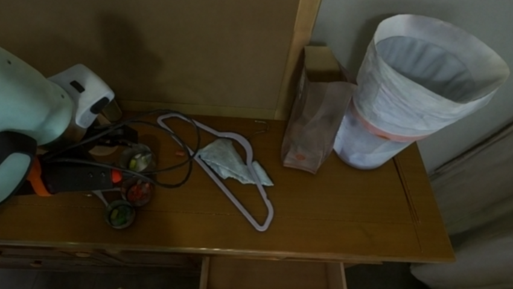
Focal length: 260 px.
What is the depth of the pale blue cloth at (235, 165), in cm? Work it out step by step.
Actual span ~ 15.7 cm
Endpoints: (207, 145), (253, 178)
Span in the image = sqrt((253 - 207)**2 + (178 - 145)**2) = 57 px
Depth = focal length * actual span / span in the image = 260 * 15.7 / 57 = 71.6 cm
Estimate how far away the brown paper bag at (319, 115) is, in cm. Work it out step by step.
Actual span ~ 29.1 cm
Endpoints: (307, 171), (333, 54)
Span in the image = sqrt((333 - 307)**2 + (171 - 54)**2) = 120 px
Depth = focal length * actual span / span in the image = 260 * 29.1 / 120 = 63.0 cm
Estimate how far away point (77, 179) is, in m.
0.375
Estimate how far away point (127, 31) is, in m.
0.584
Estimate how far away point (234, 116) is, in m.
0.799
